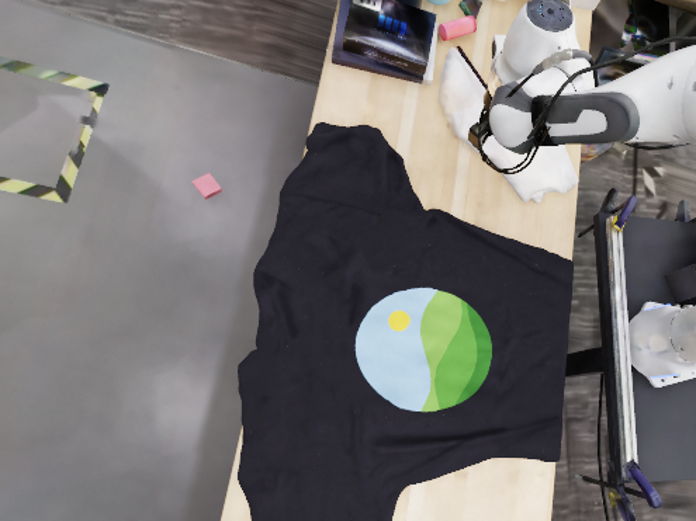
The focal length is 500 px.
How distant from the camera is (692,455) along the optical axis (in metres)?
0.90

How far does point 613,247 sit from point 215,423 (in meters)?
1.48

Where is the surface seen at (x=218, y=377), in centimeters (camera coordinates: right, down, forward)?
(-43.2, 42.2, 193.0)

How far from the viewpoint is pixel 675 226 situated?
1046 millimetres

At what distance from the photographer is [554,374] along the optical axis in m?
0.95

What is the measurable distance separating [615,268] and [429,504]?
612 millimetres

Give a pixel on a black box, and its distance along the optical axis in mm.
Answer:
[387, 18], 1102 mm

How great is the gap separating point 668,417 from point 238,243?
5.302 ft

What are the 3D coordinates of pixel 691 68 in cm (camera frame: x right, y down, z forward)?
(36.1, -20.8, 47.7)

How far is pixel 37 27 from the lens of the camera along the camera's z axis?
90.58 inches

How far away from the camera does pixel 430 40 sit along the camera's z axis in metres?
1.09

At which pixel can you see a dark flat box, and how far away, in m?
(349, 58), 1.116 m

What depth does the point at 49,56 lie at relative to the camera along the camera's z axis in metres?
2.27

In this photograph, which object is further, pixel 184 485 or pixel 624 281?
pixel 184 485

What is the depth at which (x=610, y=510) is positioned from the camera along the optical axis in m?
1.77

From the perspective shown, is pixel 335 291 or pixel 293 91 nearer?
pixel 335 291

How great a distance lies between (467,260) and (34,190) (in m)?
1.70

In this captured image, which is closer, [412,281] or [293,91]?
[412,281]

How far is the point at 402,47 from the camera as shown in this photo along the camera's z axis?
3.561 feet
